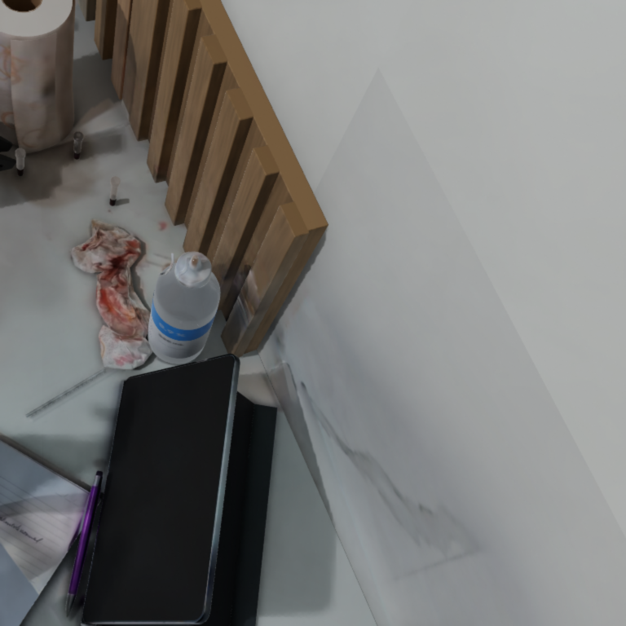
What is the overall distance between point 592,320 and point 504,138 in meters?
0.120

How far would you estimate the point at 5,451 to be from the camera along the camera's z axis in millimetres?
942

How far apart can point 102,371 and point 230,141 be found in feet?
1.066

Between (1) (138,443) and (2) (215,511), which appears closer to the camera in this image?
(2) (215,511)

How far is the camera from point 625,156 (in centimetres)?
45.3

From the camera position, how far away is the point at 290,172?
2.625 ft

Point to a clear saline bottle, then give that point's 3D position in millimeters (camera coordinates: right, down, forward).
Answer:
[176, 340], at (-147, 29, 962)

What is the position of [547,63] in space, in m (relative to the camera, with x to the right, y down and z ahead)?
(0.127, -0.135, 0.483)

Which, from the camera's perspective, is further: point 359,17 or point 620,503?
point 359,17

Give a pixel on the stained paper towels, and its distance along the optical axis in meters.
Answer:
(124, 347), 1.009 meters

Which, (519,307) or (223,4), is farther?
(223,4)

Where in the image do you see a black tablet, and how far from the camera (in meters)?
(185, 519), 0.862 meters

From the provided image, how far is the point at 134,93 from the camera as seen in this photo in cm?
108.5

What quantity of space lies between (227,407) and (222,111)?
0.288 m

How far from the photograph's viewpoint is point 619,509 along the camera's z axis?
54.3 centimetres

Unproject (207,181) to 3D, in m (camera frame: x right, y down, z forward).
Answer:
(-0.111, -0.139, 0.940)

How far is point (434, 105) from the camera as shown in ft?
1.936

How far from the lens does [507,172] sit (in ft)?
1.778

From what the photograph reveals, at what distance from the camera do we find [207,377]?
3.022ft

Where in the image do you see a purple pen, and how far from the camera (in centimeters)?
(74, 579), 91.1 centimeters

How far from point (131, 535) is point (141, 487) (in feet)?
0.163
